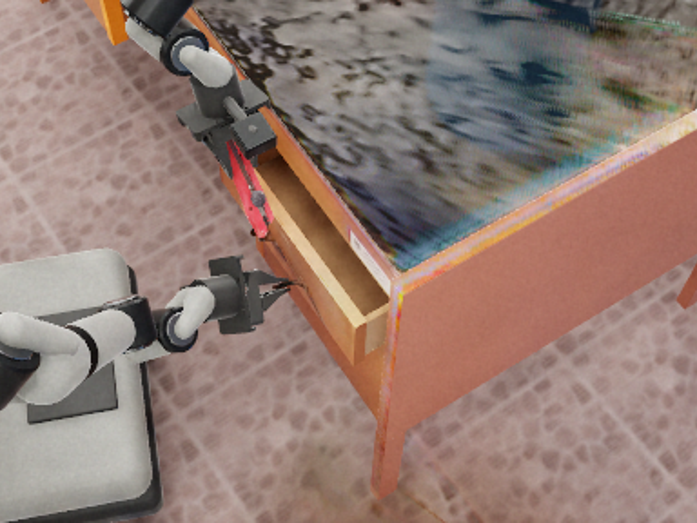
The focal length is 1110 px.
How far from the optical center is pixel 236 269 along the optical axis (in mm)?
1441

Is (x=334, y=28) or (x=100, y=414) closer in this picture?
(x=334, y=28)

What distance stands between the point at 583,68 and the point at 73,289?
3.194ft

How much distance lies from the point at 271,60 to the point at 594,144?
0.450m

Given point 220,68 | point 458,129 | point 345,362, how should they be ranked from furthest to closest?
point 345,362 → point 458,129 → point 220,68

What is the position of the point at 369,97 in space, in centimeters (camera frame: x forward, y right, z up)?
(149.3, 2.8, 22.1)

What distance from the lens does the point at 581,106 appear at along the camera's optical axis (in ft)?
4.891

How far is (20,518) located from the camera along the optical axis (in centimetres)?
180.5

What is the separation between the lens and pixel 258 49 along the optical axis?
1533mm

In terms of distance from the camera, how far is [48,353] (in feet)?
3.658

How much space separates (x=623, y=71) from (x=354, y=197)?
1.390 ft

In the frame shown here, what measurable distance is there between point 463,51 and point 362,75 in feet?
0.484

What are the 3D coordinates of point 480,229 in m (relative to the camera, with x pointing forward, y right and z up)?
(1.388, 0.164, 0.040)

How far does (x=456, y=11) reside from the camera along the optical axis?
1.575 meters

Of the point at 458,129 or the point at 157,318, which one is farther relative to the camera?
the point at 458,129

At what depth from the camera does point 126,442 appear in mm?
1821

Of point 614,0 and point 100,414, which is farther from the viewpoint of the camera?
point 100,414

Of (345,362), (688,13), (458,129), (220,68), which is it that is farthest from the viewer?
(345,362)

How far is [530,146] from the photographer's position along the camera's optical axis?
145.5 centimetres

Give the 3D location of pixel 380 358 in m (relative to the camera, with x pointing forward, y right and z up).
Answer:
(1.579, 0.045, -0.138)

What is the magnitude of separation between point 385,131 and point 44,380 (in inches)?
22.69

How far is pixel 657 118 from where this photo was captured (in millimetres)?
1482

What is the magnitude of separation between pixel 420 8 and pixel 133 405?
0.812 m
